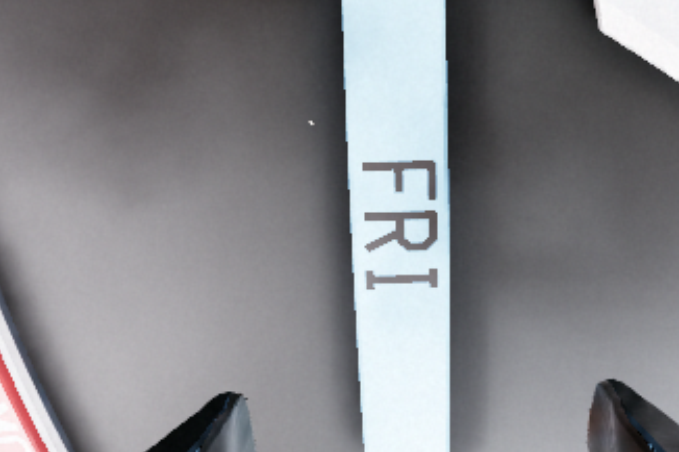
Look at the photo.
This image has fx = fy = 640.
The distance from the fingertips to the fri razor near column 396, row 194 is 4.2 cm.
